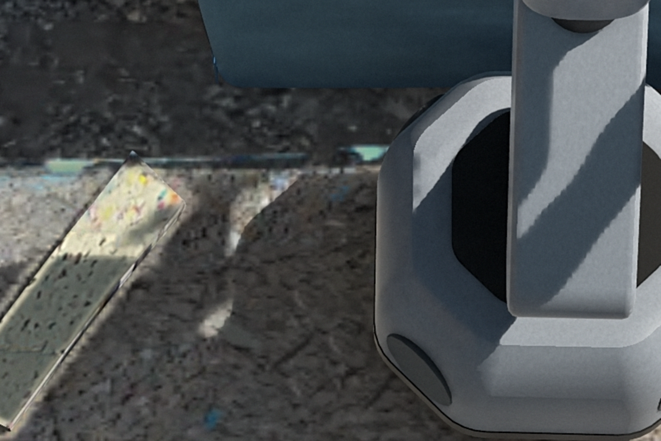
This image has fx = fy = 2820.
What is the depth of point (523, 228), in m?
3.783
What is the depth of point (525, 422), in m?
4.221
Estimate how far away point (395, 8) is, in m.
4.277
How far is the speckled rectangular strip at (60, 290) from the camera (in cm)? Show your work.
Actual span ≈ 12.0 cm
Edges: (37, 272), (95, 317)
Apparent span = √((95 − 37)² + (317 − 272)²) = 73 px
Depth = focal length × actual span ÷ apparent span = 2820 × 12.0 ÷ 73 = 463.6 cm
